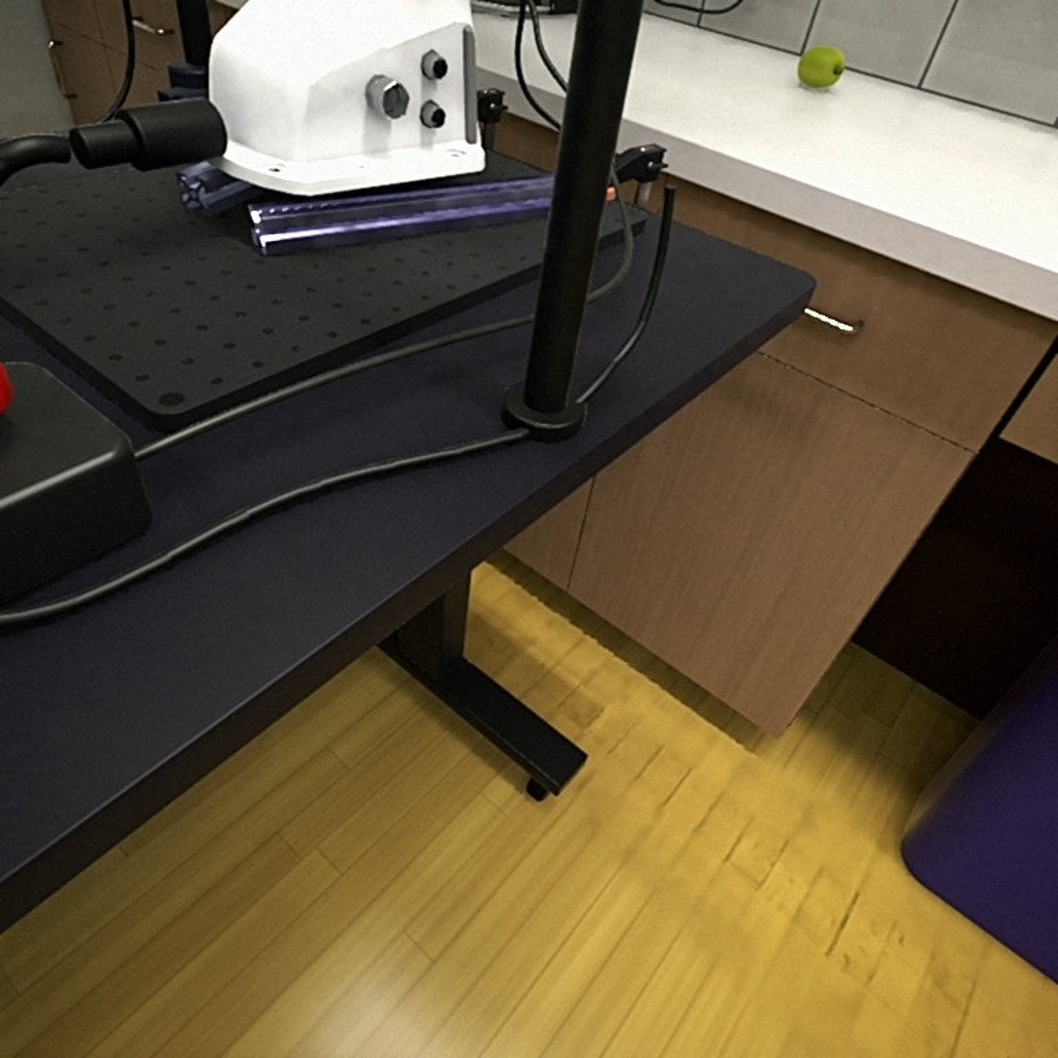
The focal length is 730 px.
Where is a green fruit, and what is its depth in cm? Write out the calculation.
Position in the image: (823, 75)
Endpoints: (797, 67), (844, 67)
Span in the image = 844 − 797 = 47 px
Actual span ≈ 6.2 cm
Distance from the camera = focal length × actual span / span in the image = 730 × 6.2 / 47 = 96.3 cm
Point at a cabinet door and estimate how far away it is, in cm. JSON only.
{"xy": [799, 462], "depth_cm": 91.1}
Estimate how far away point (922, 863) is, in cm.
109.4
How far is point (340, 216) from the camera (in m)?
0.499
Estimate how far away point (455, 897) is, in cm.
102.2
